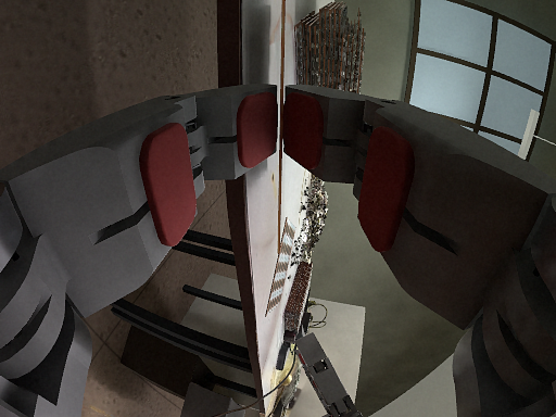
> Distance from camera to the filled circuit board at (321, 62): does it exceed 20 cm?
yes
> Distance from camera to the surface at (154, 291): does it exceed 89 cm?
yes
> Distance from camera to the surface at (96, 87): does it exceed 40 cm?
yes
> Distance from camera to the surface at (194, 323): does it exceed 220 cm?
no
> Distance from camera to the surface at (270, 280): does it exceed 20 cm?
yes
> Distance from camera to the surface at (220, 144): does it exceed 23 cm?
no
